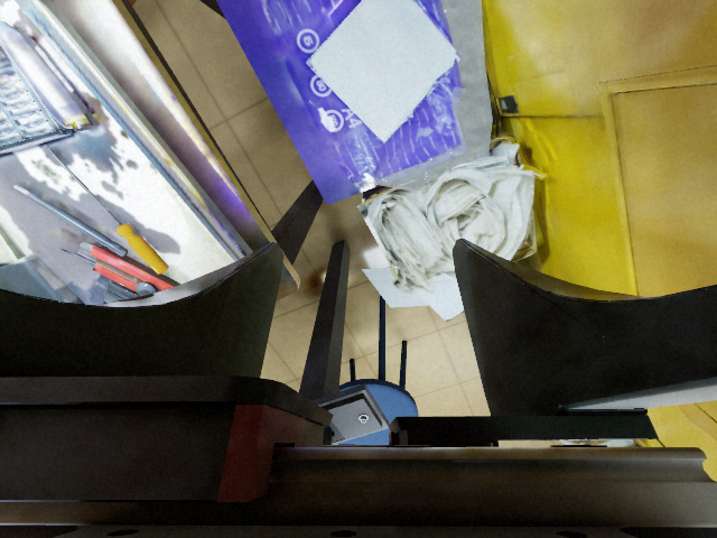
Prompt: How far is it from the screwdriver at (x=126, y=231) over to the crumpled white bags at (x=490, y=197)? Tell me briefly.
Response: Close to 59.4 cm.

Prompt: Kindly provide the distance between the pale grey paper sheet at (x=376, y=42) and the purple wrapped packs at (x=329, y=159). Tell me briefly.
Response: roughly 22.3 cm

Prompt: How far away from the viewer does the yellow furniture at (x=679, y=141) sit? Tell me briefly.
Response: Estimated at 30.6 cm.

